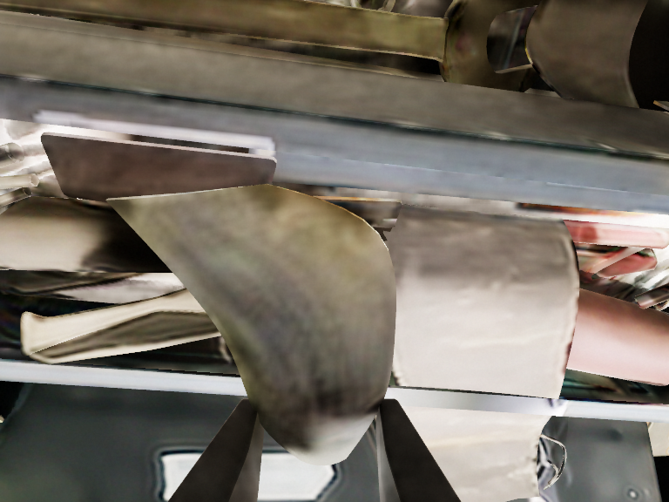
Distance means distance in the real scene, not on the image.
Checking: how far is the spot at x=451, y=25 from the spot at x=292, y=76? 4.0 inches
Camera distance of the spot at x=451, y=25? 7.4 inches
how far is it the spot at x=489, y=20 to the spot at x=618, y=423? 7.1 inches
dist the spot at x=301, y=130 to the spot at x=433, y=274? 2.3 inches
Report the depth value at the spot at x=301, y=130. 3.9 inches
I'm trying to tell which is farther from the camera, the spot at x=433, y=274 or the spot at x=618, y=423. The spot at x=618, y=423
